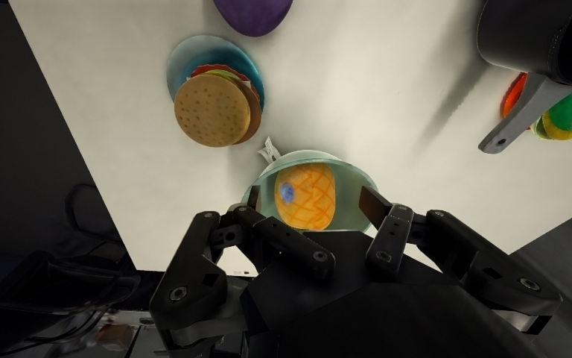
Question: Determine the physical width of the toy hamburger at pixel (214,118).
Answer: 0.064 metres wide.

Question: i need the depth for the toy hamburger at pixel (214,118)
Answer: Around 0.163 metres.

